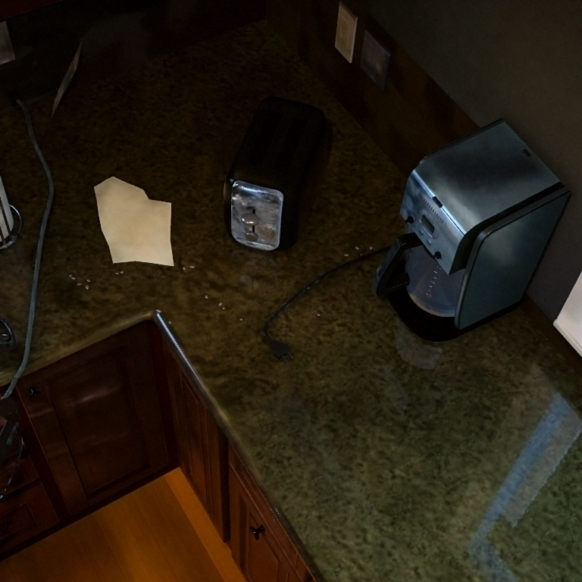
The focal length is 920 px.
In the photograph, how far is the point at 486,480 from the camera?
5.264ft

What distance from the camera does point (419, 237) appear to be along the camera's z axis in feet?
5.30

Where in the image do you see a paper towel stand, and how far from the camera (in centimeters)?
(13,237), 185.1 centimeters

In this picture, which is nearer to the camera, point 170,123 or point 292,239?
point 292,239

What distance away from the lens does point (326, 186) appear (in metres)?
1.97

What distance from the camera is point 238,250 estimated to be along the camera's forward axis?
6.114 ft

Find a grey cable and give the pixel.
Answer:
(26, 355)

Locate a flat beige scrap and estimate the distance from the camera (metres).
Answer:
[136,224], 1.879 metres

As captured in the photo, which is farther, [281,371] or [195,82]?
[195,82]

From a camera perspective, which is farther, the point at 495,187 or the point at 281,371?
the point at 281,371

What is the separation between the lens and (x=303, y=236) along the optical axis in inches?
74.44

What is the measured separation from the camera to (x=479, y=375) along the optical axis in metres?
1.72

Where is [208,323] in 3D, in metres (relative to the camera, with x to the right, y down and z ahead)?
(-0.158, 0.063, 1.761)

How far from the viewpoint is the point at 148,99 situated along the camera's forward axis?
209.4cm

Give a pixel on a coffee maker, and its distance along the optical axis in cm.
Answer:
[501, 195], 150.7 cm

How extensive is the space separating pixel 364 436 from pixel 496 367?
0.974 ft

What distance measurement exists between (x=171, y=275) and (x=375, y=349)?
1.409 ft

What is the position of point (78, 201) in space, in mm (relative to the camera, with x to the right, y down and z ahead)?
(-444, -186, 1916)

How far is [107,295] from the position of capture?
5.867 feet

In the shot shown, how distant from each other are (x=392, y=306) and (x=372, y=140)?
0.45 meters

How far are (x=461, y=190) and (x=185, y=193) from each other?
0.66 meters

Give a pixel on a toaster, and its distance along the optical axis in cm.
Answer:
[296,132], 181.2 cm
